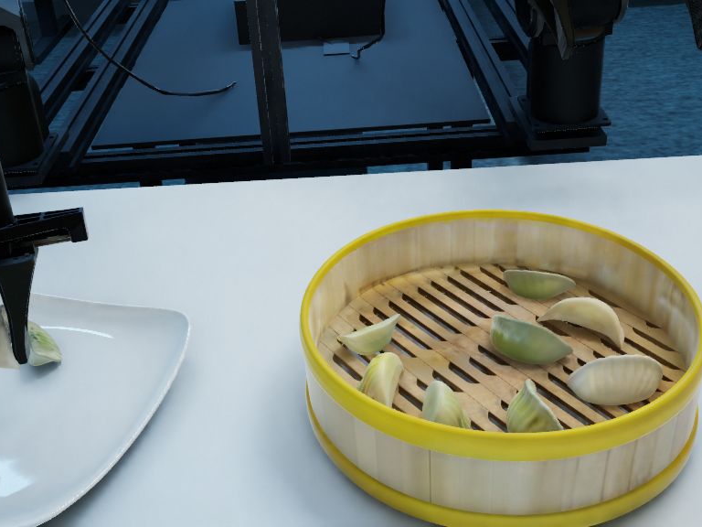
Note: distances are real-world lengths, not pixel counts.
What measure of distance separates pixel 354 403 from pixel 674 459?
0.636 feet

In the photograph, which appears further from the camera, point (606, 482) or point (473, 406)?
point (473, 406)

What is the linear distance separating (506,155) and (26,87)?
1.791ft

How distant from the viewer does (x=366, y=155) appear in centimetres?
104.5

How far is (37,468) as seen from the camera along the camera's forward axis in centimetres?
55.2

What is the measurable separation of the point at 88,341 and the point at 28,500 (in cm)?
16.3

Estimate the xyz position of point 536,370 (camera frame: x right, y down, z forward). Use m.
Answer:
(0.122, 0.070, 0.585)

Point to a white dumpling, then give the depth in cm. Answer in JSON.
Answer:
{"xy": [626, 382], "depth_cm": 54.7}

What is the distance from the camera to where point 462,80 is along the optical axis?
1.18m

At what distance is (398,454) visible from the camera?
49.7 cm

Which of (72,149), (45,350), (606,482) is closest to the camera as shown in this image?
(606,482)

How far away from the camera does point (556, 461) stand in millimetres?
474

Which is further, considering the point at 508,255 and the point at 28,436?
the point at 508,255

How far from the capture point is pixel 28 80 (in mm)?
927

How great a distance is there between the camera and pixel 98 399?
608mm

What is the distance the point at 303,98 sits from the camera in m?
1.15

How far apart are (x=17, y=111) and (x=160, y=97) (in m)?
0.32

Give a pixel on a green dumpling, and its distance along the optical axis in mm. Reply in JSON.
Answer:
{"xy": [507, 336], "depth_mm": 589}

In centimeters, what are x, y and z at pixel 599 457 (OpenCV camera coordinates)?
(13.4, 10.5, 47.9)
